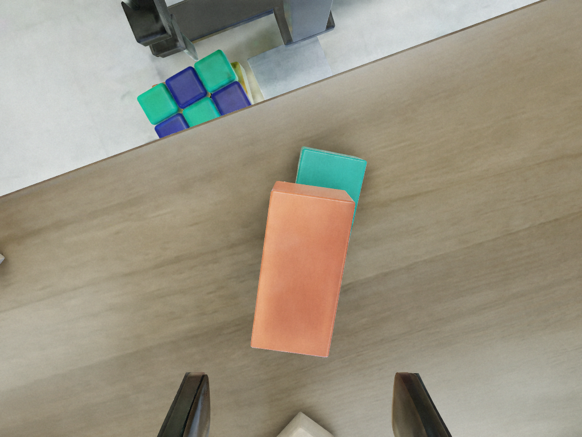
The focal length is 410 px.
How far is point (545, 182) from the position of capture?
0.699ft

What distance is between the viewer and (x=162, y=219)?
0.220m

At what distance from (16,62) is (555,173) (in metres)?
1.030

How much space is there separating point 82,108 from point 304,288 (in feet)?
2.999

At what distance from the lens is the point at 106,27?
2.802 ft

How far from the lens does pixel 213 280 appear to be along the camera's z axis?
0.226 m

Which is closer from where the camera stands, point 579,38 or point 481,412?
point 579,38

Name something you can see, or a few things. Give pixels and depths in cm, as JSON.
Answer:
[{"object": "red building block", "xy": [300, 218], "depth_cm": 14.2}]

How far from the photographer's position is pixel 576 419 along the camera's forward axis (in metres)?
0.242

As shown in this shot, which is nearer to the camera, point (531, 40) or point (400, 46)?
point (531, 40)

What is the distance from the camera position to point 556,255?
0.725ft

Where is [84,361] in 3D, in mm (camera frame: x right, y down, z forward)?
(-120, 83, 238)

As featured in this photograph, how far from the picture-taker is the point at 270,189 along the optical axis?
8.48 inches

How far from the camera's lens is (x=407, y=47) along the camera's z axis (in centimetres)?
85.2

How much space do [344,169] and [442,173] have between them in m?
0.063

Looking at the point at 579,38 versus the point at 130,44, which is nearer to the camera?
the point at 579,38

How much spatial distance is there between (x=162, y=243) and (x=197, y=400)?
0.120 meters

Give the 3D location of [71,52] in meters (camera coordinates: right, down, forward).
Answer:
(-0.468, -0.353, 0.866)
